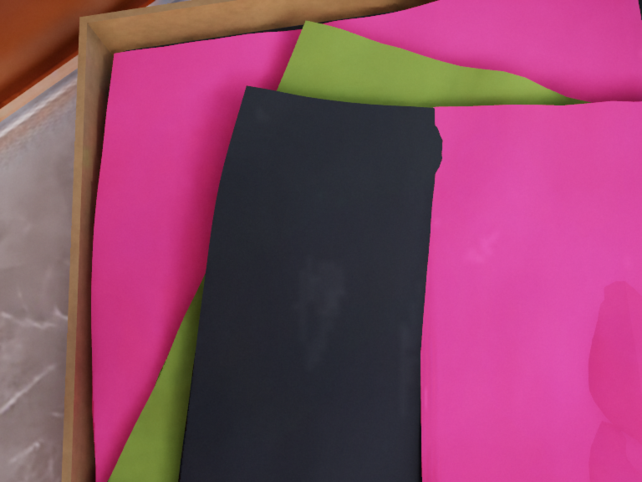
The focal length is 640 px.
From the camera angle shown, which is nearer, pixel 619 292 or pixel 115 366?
pixel 619 292

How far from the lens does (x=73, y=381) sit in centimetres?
19.9

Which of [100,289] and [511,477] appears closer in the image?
[511,477]

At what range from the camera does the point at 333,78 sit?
0.677ft

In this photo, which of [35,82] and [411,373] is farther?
[35,82]

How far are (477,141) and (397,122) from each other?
0.079ft

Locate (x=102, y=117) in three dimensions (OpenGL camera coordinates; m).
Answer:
(-0.082, 0.046, -0.241)

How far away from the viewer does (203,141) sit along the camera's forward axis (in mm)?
218

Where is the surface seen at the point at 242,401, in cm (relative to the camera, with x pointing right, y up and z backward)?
(-2.2, -4.4, -17.8)

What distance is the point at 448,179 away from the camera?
0.604ft

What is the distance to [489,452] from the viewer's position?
0.161 meters

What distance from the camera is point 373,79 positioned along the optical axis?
20.5 cm

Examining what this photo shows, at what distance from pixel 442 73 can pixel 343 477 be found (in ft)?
0.408

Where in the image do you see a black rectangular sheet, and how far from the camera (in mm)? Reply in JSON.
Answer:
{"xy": [328, 175], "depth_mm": 189}

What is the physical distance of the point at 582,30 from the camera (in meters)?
0.211

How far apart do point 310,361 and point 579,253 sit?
3.08 inches

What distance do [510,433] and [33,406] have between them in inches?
7.30

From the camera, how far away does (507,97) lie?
19.5 centimetres
